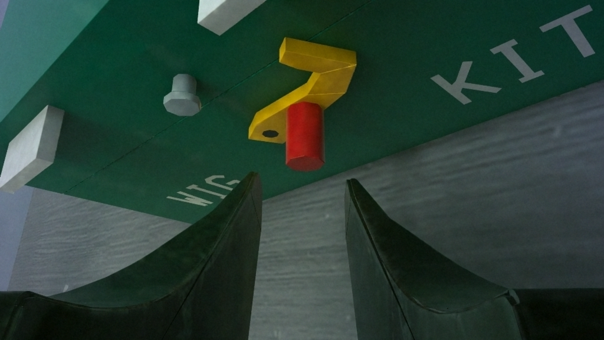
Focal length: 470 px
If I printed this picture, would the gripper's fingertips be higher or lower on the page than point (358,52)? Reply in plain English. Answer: In the picture, the gripper's fingertips appear lower than point (358,52).
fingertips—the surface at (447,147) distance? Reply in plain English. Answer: Right now, the surface at (447,147) is 78 mm from the gripper tips.
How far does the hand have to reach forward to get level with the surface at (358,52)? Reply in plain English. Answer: Looking down the gripper's axis, the fingertips are behind the surface at (358,52) by 30 mm.
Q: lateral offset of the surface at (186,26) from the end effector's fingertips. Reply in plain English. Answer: The TCP must translate sideways to align with the surface at (186,26), by 31 mm to the left.
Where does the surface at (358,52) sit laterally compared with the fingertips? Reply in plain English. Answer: To be in line with the surface at (358,52), the fingertips should slide 18 mm to the right.
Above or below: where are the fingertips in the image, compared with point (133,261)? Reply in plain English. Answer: In the image, the fingertips are above point (133,261).
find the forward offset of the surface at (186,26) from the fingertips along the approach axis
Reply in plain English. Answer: Along the tool axis, the surface at (186,26) sits beyond the tool tip by 27 mm.
